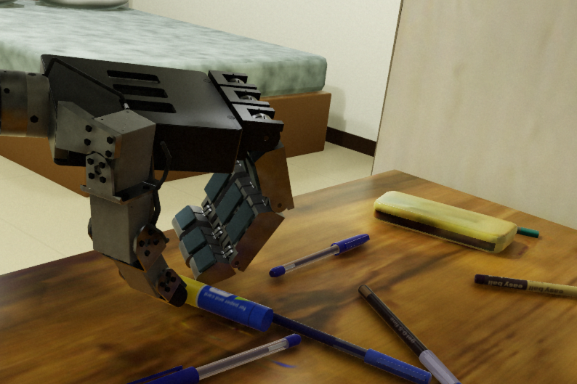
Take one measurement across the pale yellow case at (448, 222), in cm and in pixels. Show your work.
Physical size: about 15.1 cm
Endpoints: (374, 203), (512, 240)
Apparent size = sqrt((512 - 374)^2 + (240 - 203)^2) = 143 px
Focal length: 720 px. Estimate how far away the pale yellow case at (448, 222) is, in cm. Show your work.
Depth = focal length * physical size / apparent size = 720 * 15.1 / 143 = 76.0 cm
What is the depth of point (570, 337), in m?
0.589
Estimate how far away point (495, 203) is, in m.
0.900
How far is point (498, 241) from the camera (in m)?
0.732
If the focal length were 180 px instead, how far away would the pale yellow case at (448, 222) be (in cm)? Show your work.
Depth = focal length * physical size / apparent size = 180 * 15.1 / 143 = 19.0 cm
